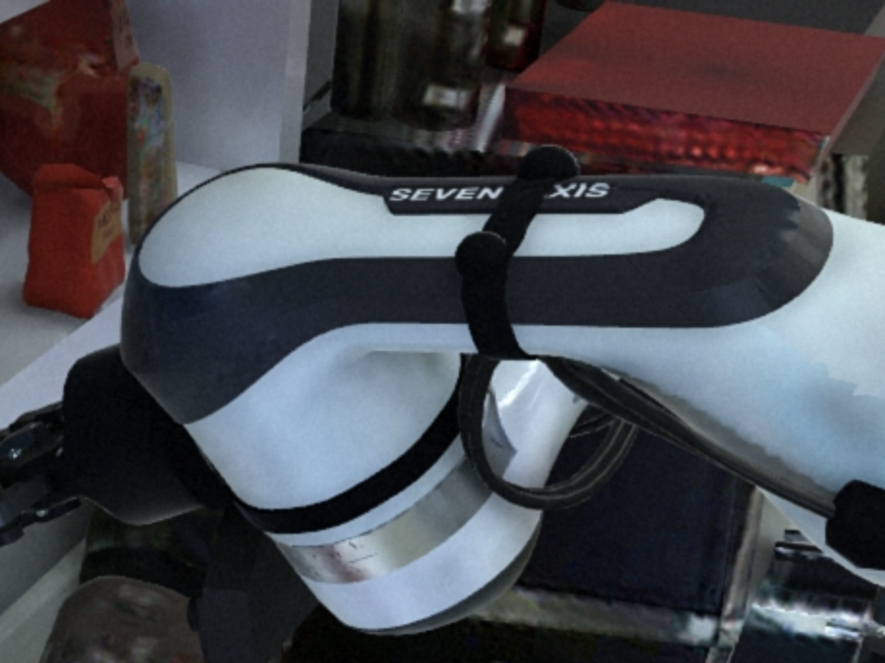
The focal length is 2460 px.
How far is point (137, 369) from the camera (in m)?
0.826
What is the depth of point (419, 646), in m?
1.949
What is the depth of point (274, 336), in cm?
79.6
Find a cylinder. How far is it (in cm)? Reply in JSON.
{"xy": [452, 85], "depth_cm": 179.9}
